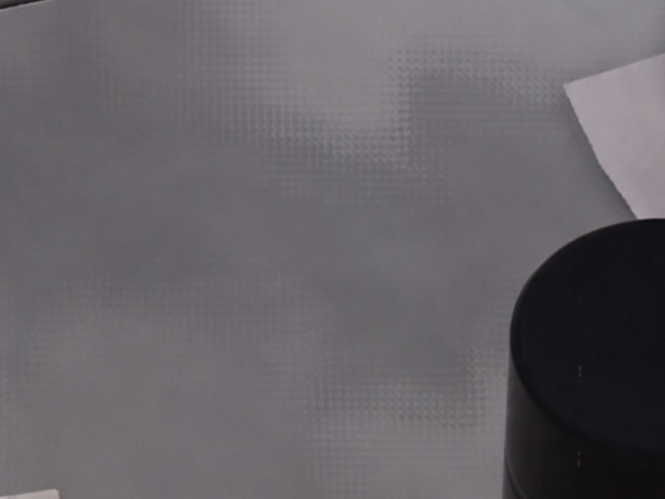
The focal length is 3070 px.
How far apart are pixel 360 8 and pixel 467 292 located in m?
0.122

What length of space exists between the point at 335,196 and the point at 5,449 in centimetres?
13.2

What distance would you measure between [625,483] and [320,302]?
28.4 centimetres

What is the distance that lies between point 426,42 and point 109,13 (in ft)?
0.332

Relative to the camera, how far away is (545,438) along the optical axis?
0.625m

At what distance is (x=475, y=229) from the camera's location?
91.1cm

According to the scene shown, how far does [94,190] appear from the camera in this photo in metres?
0.923

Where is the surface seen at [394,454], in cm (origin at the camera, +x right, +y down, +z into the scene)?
(1.7, 5.7, 85.7)

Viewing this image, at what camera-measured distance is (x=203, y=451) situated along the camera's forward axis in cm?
85.8

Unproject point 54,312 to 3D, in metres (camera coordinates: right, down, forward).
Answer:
(-0.081, 0.018, 0.892)

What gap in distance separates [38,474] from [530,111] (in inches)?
7.79

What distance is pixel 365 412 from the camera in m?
0.866

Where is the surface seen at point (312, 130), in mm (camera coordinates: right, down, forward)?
(-6, -36, 938)

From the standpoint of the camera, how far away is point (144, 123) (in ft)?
3.088

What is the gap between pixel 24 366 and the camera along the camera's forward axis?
0.879 meters

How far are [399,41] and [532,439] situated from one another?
0.348m

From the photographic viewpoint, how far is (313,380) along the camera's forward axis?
87.4cm

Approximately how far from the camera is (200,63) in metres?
0.958
